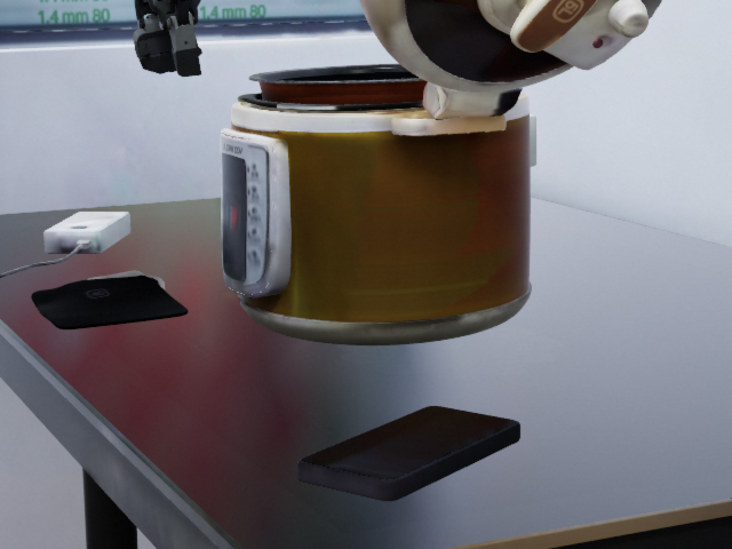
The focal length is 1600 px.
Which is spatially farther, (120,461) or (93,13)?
(93,13)

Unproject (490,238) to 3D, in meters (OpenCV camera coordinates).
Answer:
(0.109, -0.032, 1.406)

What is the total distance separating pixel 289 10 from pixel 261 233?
3.538ft

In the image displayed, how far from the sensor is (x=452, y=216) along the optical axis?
137.8cm

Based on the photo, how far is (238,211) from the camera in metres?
1.424

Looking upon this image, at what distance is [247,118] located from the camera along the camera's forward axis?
141.4 cm

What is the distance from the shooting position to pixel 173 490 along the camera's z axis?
1053 mm

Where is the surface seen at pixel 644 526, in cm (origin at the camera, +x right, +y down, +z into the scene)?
(17.3, 15.6, 99.2)

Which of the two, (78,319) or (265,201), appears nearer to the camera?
(265,201)

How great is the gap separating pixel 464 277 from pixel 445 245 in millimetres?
36

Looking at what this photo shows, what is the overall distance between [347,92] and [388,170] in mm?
80

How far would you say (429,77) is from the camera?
4.151ft

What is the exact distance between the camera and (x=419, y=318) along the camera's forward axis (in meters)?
1.388

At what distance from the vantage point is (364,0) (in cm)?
121.3

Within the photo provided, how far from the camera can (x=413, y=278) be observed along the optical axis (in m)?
1.378

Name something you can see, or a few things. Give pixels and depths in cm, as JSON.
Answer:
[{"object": "black phone", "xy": [399, 464], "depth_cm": 105.1}, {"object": "thin black sheet", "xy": [152, 303], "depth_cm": 159.4}, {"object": "white power bank cable", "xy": [88, 244], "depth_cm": 188.7}]

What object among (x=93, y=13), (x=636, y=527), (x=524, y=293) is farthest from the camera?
(x=93, y=13)

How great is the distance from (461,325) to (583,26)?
0.965 feet
